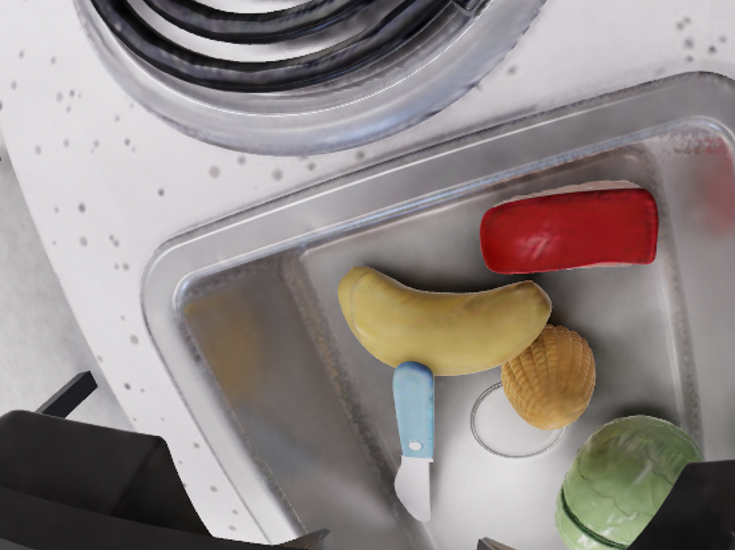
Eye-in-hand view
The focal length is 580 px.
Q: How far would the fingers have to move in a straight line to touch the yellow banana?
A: The yellow banana sits 73 mm from the gripper's fingertips.
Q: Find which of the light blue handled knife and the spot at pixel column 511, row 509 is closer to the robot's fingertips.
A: The jaws are nearer to one of the light blue handled knife and the spot at pixel column 511, row 509, namely the light blue handled knife.
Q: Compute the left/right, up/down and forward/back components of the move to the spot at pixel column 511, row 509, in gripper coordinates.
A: In the end effector's own frame, reaching the spot at pixel column 511, row 509 takes a move of 46 mm right, 76 mm down and 85 mm forward.
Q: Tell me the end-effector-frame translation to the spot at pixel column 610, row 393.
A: The hand-frame displacement from the fingertips to the spot at pixel column 610, row 393 is 83 mm right, 10 mm down and 86 mm forward.
